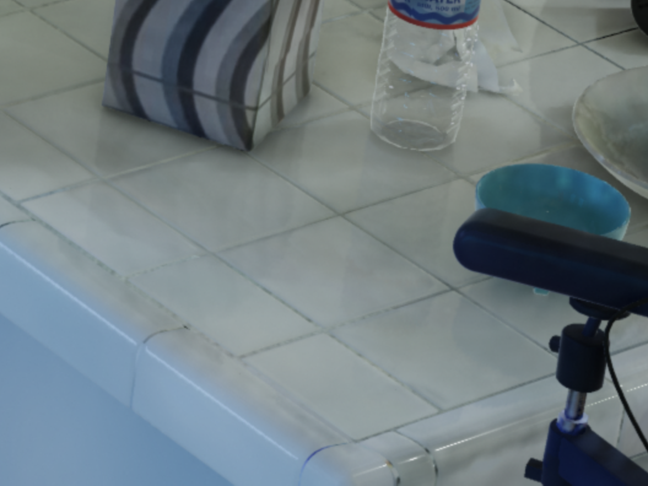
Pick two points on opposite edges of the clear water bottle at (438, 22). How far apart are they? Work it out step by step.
Actual size ~ 6.1 cm
Edges: (386, 15), (476, 28)
Apparent size = sqrt((476 - 386)**2 + (28 - 15)**2) = 91 px
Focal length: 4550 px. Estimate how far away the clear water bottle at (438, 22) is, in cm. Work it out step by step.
Distance = focal length * actual size / apparent size = 4550 * 6.1 / 91 = 305.0 cm
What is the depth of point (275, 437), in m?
2.744
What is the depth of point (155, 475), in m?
2.868
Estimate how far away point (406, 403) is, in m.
2.797
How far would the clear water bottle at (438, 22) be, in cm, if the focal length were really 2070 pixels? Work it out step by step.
Distance = focal length * actual size / apparent size = 2070 * 6.1 / 91 = 138.8 cm
